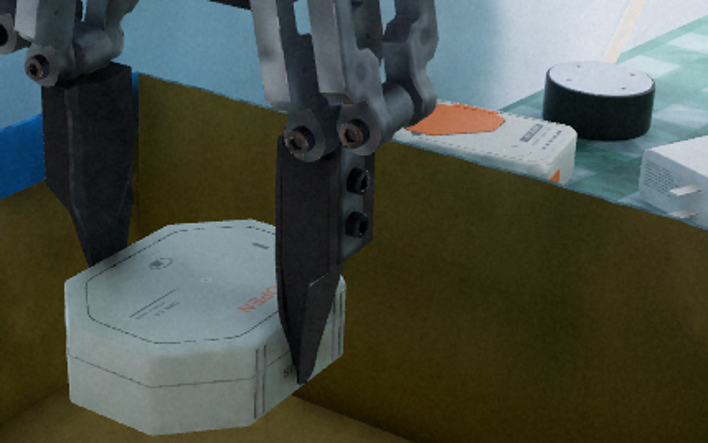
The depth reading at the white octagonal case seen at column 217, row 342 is 32.2 cm.
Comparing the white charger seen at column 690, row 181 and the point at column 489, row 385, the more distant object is the white charger seen at column 690, row 181.
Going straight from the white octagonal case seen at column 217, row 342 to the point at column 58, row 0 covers 8.1 cm.
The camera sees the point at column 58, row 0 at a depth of 32.0 cm.
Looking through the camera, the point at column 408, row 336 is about 55.0 cm away.
